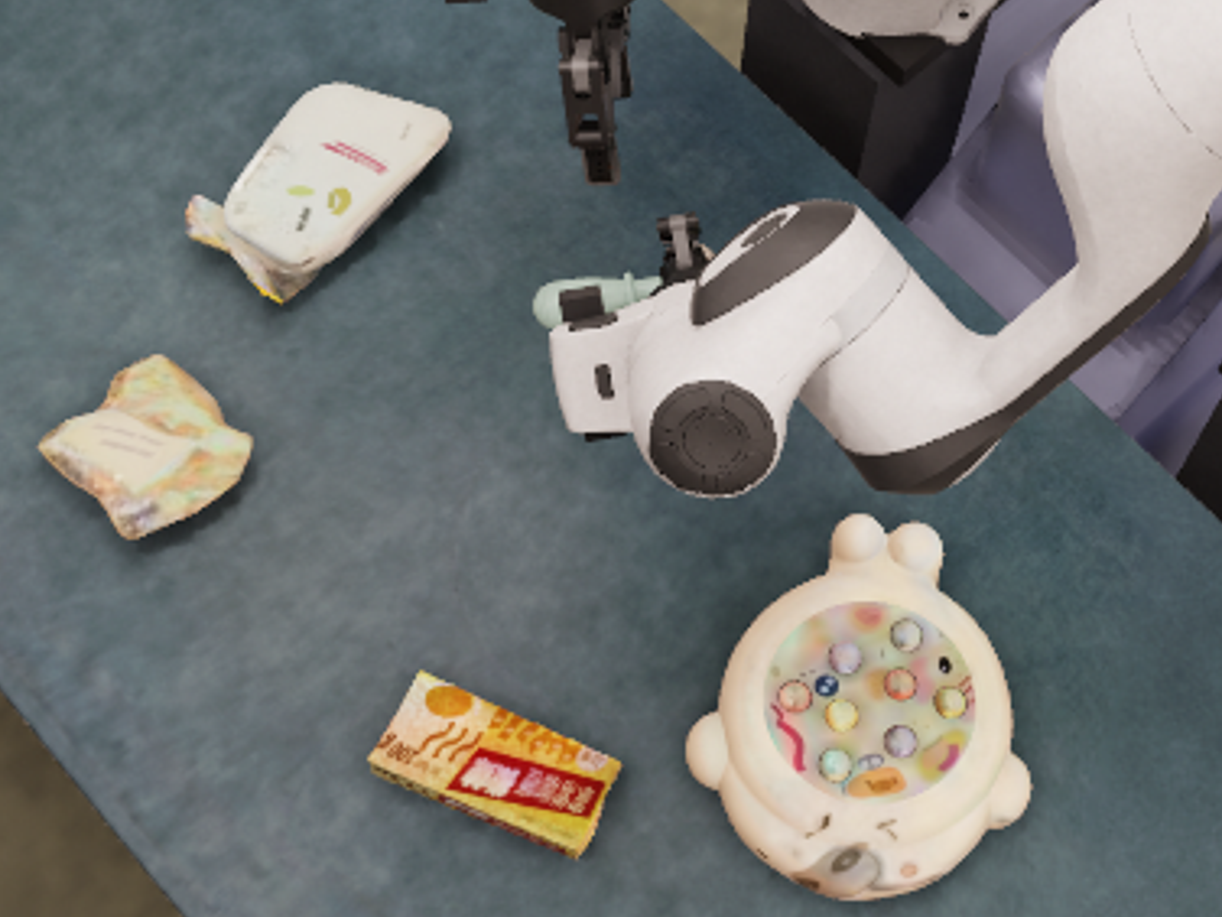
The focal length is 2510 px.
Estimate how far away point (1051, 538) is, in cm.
179.5
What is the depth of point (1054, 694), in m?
1.75
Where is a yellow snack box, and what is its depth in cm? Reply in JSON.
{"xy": [531, 775], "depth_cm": 166.9}
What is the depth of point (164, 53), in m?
1.92
